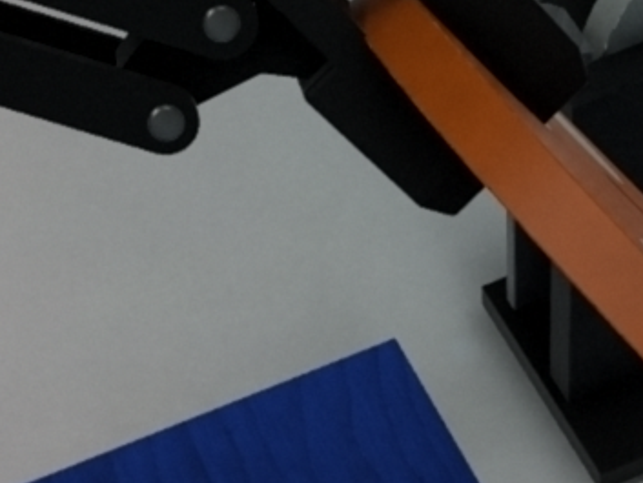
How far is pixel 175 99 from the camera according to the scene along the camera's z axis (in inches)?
10.46

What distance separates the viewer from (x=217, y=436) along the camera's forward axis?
0.360 meters

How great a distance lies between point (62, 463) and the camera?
495 millimetres

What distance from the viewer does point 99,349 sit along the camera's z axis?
0.510 metres

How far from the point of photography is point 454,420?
49.6 centimetres

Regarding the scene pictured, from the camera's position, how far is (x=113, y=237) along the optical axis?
525 millimetres

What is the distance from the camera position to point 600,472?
48.0cm

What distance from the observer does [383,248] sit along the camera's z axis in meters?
0.520

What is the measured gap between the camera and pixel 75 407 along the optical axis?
1.648 feet
